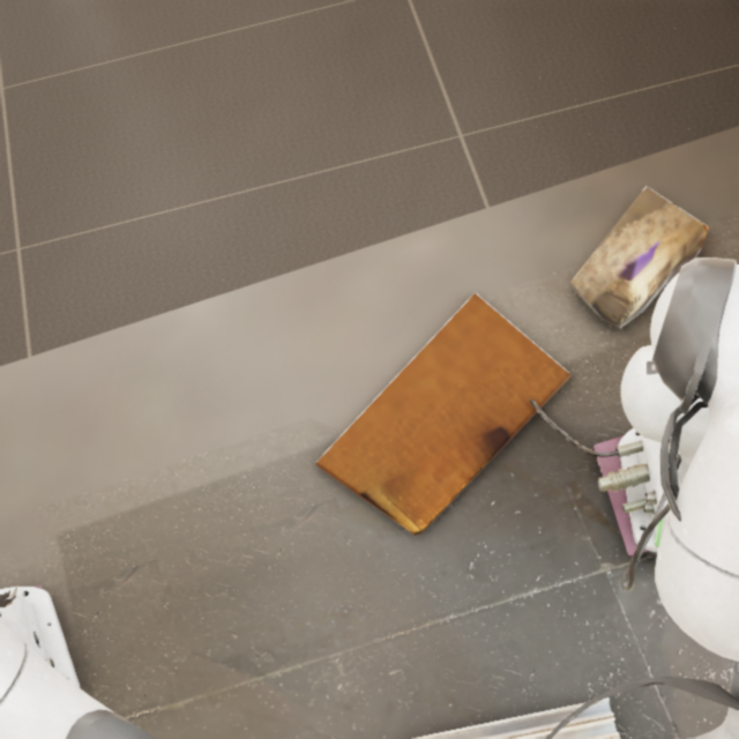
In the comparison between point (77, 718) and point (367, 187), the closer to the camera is point (77, 718).
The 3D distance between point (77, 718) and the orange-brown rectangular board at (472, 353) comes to 0.94 m.
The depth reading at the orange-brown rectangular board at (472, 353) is 1.68 m.
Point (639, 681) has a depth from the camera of 1.01 m.
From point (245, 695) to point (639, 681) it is 0.62 m.
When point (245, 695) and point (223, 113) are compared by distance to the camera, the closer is point (245, 695).
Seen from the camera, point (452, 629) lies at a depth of 1.49 m.
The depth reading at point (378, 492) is 1.59 m.
